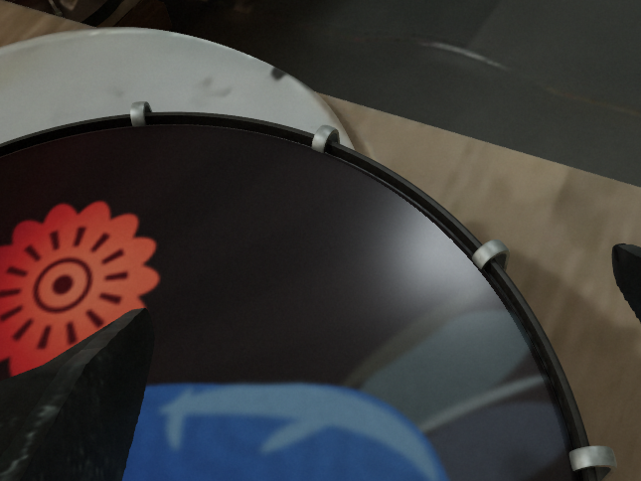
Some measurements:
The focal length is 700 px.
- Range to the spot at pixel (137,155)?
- 296 millimeters
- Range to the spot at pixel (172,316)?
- 252 millimeters
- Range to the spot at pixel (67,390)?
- 93 millimeters
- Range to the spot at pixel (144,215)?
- 278 millimeters
